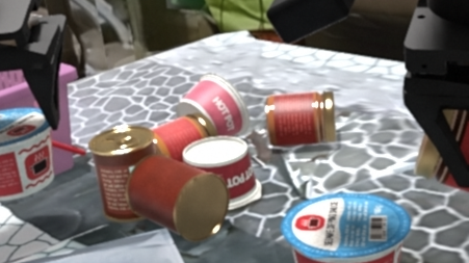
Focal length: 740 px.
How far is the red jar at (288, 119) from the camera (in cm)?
67.5
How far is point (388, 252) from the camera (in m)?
0.449
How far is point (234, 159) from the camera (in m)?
0.599
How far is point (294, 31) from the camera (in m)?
0.394
